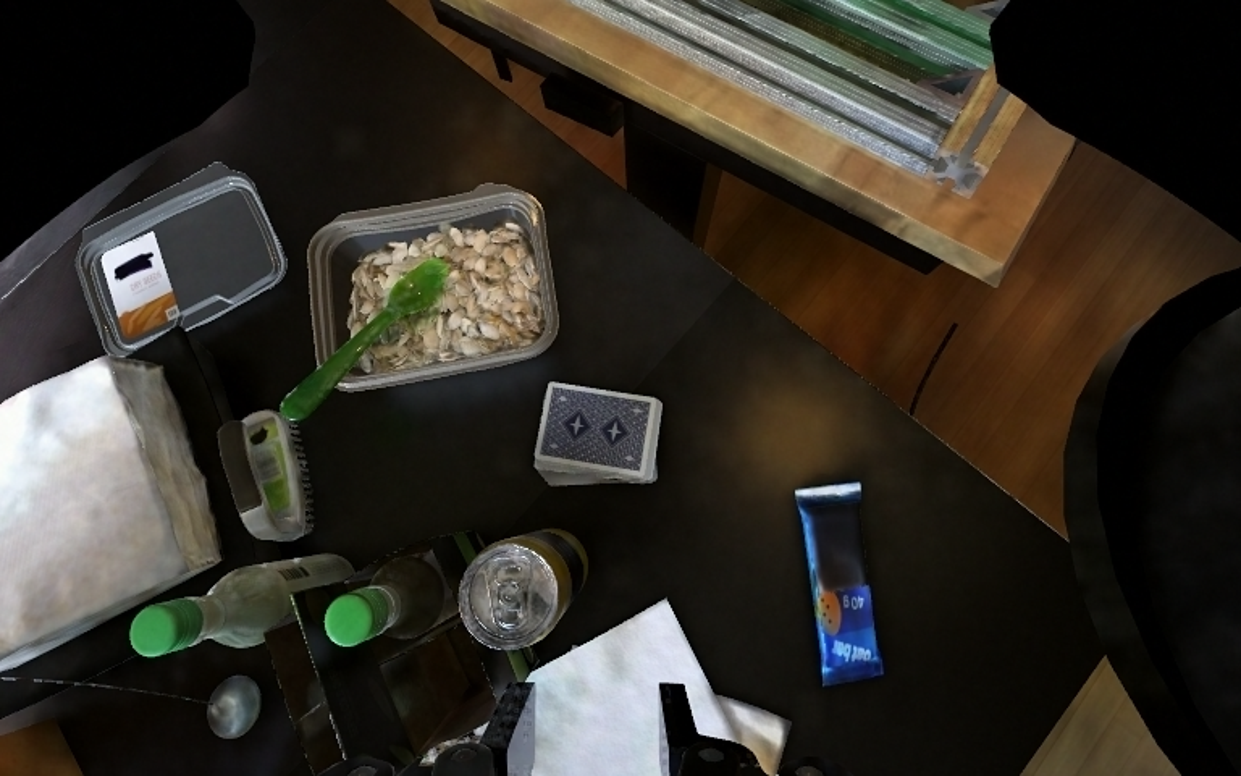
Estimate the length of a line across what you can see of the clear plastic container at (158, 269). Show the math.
True size ≈ 16.9 cm
Opposite edges: (89, 305), (266, 214)
Size in the image = √((266 − 89)² + (305 − 214)²) = 199 px
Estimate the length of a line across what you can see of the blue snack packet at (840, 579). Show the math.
True size ≈ 13.8 cm
Opposite edges: (827, 485), (855, 680)
Size in the image = √((855 − 827)² + (680 − 485)²) = 197 px
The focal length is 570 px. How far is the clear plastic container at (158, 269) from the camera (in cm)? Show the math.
Distance from the camera = focal length × true size / size in the image = 570 × 16.9 / 199 = 48.4 cm
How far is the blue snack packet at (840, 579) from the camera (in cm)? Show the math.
Distance from the camera = focal length × true size / size in the image = 570 × 13.8 / 197 = 39.9 cm
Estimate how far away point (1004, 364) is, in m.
1.202
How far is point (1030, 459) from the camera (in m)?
1.161
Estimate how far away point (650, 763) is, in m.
0.407
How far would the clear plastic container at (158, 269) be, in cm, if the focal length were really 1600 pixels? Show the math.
Distance from the camera = focal length × true size / size in the image = 1600 × 16.9 / 199 = 135.9 cm
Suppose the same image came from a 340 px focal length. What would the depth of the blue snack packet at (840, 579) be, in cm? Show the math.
Distance from the camera = focal length × true size / size in the image = 340 × 13.8 / 197 = 23.8 cm
